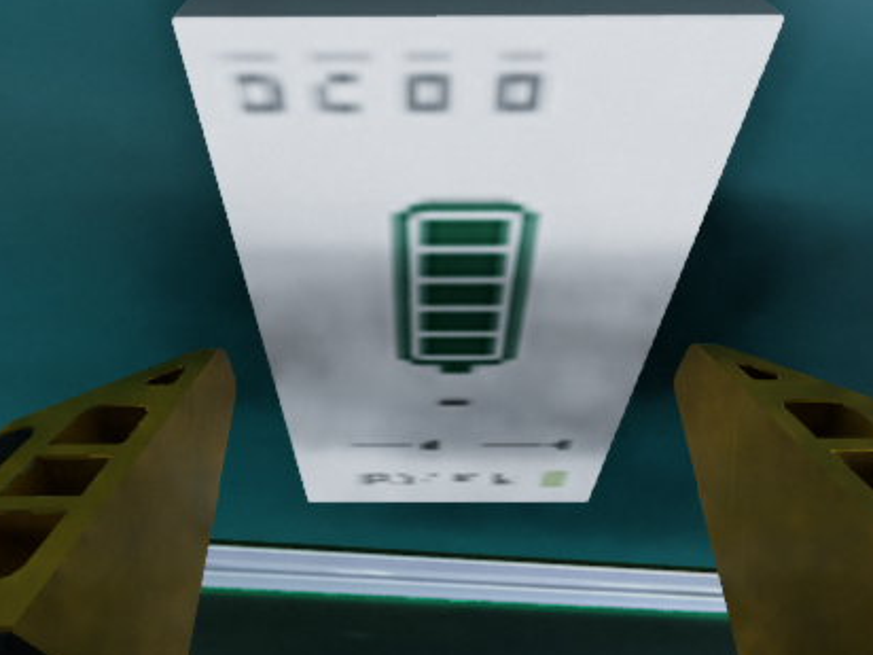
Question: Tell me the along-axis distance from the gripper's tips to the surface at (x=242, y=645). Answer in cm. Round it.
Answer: 3 centimeters

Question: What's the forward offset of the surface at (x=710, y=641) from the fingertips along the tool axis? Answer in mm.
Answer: 26 millimeters

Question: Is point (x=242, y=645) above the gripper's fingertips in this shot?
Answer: No

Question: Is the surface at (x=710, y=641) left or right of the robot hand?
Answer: Right

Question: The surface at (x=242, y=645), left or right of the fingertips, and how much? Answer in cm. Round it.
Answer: 11 centimeters to the left

